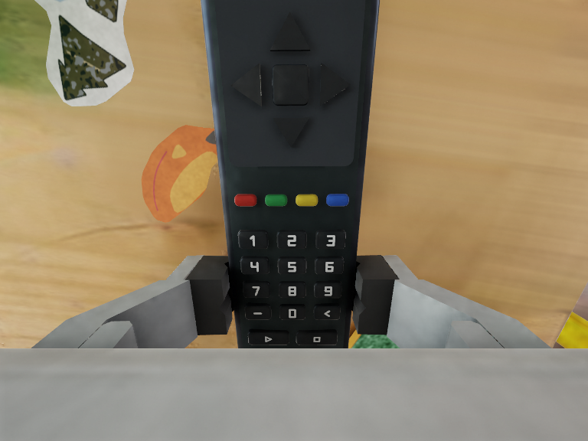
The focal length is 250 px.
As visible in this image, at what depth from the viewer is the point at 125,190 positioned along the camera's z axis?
0.129m

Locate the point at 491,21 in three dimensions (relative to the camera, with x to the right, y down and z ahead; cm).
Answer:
(8.6, -8.7, 11.0)

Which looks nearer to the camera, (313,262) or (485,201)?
(313,262)

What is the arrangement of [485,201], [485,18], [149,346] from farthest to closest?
[485,201] > [485,18] > [149,346]

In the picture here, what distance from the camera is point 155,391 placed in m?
0.027

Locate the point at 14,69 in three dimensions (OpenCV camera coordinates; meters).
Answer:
(-0.123, -0.067, 0.112)

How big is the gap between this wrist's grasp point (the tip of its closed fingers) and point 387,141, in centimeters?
8.3

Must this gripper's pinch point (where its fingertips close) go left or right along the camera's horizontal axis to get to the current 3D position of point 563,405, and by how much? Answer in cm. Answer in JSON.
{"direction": "right", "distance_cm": 2.7}

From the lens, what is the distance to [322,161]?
61 millimetres

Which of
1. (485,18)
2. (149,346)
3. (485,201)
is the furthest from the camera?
(485,201)

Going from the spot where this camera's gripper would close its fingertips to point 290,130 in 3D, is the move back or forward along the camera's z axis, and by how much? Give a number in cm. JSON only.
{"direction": "back", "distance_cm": 2.8}

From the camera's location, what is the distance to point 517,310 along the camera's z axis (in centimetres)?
15.7

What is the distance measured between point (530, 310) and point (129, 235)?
241mm

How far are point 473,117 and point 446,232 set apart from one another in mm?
59

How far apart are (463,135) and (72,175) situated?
0.639 feet

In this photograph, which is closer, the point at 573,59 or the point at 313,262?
the point at 313,262

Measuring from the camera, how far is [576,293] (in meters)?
0.155

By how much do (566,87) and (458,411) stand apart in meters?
0.167

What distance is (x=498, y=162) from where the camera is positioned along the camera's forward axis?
0.424ft

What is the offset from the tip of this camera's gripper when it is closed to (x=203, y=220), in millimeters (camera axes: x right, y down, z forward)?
(-48, -18, 49)

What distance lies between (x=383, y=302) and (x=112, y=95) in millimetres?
141

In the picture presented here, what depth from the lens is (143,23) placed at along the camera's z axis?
108 mm

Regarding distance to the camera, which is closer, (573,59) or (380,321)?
(380,321)

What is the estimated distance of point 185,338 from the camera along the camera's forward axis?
67mm

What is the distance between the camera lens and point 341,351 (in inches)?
1.31

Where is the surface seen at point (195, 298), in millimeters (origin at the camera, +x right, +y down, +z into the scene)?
(-26, 21, 67)

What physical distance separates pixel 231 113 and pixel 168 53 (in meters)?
0.083
